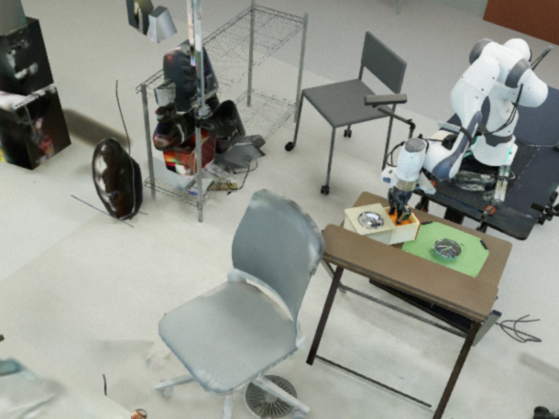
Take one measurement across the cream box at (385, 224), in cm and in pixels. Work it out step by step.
Actual span: about 29.1 cm
Edges: (345, 214), (417, 232)
Apparent span = sqrt((417 - 345)^2 + (232 - 214)^2) = 74 px
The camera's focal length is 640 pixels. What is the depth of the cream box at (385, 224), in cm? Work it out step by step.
Depth = focal length * actual span / apparent span = 640 * 29.1 / 74 = 251.7 cm
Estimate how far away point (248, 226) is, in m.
2.412
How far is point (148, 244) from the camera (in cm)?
339.5
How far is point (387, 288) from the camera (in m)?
3.227
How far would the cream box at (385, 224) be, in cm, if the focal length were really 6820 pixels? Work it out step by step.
Depth = focal length * actual span / apparent span = 6820 * 29.1 / 74 = 2681.9 cm
